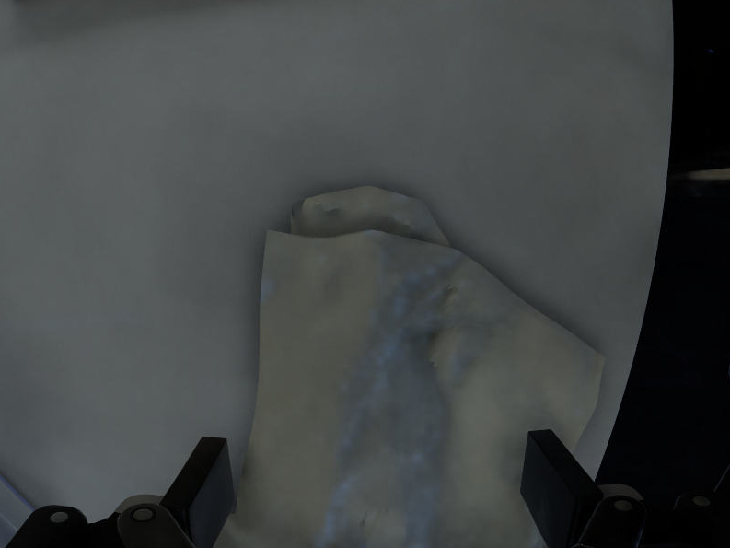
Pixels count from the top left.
Which is nearest the camera out of point <694, 495> and point <362, 78>? Return JSON.
Answer: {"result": "point <694, 495>"}
Find the real distance, not the image one, between point <694, 495> and point <504, 73>. I need it in metres. Return JSON.
Answer: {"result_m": 0.14}
From this vantage point, how far off is point <172, 89>? I need it in metres. Return JSON.
Answer: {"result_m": 0.15}
Does point <504, 73> fall at a range of less than 0.07 meters from the camera? Return JSON.
Answer: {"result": false}
how far away is point <20, 403> from the camera in this shot
I need it in metres. Return JSON.
Answer: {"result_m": 0.16}
Range to point <196, 300>? I need it in metres. Return JSON.
Answer: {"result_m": 0.16}
So how far away from us is point <469, 508> in this picture? I need it in metres. Return JSON.
Answer: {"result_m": 0.16}
